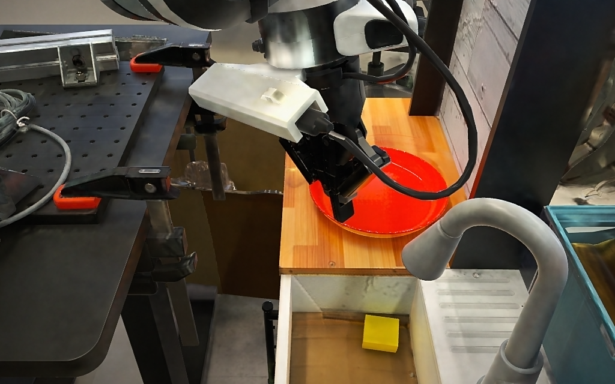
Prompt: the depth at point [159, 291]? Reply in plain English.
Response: It's 83.4 centimeters away.

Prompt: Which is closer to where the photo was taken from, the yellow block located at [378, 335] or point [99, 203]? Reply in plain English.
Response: point [99, 203]

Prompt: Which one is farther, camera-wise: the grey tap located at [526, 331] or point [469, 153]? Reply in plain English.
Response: I'd go with the grey tap located at [526, 331].

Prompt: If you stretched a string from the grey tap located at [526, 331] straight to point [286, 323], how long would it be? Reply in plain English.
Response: Around 25.3 centimeters.

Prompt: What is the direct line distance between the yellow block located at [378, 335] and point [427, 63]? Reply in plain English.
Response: It comes to 42.7 centimeters.

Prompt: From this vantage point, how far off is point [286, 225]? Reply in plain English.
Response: Point [286, 225] sits about 66.9 centimeters away.

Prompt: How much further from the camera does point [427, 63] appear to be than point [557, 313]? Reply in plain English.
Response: 37.3 centimeters behind.

